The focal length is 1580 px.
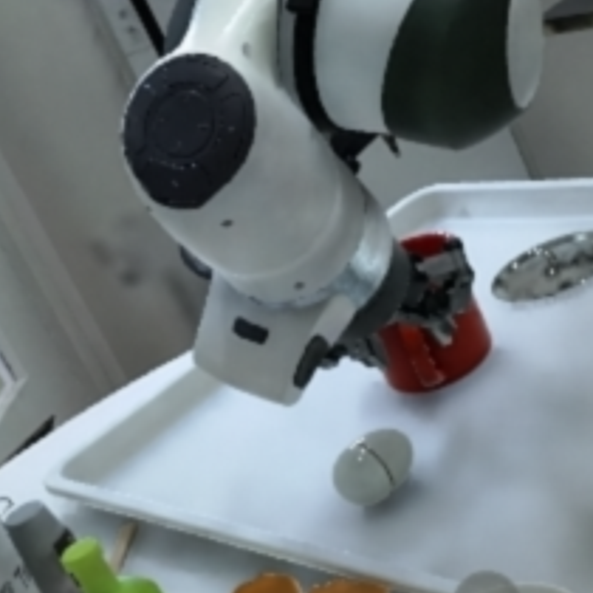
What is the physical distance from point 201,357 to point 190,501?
0.873 feet

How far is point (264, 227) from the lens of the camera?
0.745 m

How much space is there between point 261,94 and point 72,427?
674 mm

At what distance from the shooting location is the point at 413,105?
0.747 meters

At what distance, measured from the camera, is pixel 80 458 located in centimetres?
119.5

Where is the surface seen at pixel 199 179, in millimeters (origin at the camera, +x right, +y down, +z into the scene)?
(-44, -53, 720)

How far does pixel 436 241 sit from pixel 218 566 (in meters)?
0.276

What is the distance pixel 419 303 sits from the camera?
0.967 metres

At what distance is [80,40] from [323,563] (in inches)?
82.24

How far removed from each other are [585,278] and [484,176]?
1647mm

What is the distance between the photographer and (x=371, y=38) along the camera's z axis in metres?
0.744

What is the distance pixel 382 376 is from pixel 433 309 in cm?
17.1

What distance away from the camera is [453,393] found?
3.515 feet

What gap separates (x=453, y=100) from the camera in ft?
2.421

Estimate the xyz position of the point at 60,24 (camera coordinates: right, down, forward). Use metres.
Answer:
(-0.418, -0.482, 2.846)

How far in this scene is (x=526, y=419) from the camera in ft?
3.262

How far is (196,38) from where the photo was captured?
75.1cm

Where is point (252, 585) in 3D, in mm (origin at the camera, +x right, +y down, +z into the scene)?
(-25, 166, 900)
